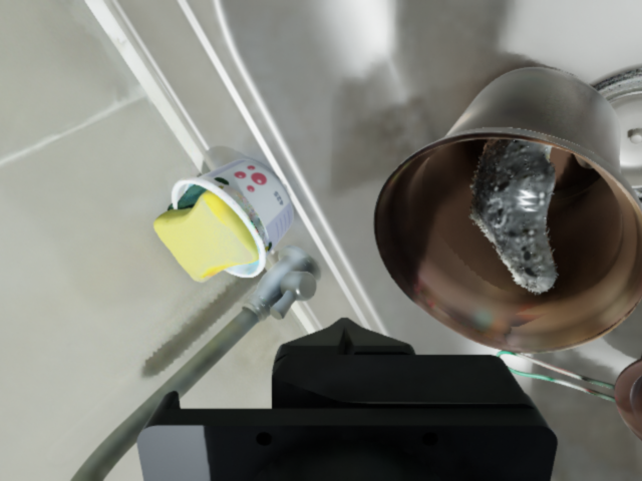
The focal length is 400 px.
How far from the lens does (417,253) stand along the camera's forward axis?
0.28 meters

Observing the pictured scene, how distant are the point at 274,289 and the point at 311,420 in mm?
271

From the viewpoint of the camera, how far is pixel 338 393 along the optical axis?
110 millimetres

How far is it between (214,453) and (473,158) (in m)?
0.33

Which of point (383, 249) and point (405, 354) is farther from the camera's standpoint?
point (383, 249)

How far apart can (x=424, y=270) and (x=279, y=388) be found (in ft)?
0.64

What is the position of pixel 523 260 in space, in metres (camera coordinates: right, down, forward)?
(0.132, 0.013, 0.252)

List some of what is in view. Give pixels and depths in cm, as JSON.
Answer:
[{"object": "white tub", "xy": [272, 219], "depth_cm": 32.1}, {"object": "steel wool scourer", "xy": [502, 190], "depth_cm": 25.7}, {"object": "gray faucet spout", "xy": [87, 472], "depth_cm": 26.9}, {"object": "grey faucet handle", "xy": [297, 282], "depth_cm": 35.0}]

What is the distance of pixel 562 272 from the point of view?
0.852 feet

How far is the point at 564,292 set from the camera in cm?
24.3

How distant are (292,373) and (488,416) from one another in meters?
0.05

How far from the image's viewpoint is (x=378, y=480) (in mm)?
85

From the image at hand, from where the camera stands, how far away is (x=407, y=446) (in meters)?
0.10

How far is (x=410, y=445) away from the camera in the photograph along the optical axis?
95mm

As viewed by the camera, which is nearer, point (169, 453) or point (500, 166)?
point (169, 453)

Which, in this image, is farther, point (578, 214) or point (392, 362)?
point (578, 214)

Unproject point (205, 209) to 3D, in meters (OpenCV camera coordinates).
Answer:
(-0.086, -0.023, 0.299)

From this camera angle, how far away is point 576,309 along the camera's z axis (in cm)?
22.8
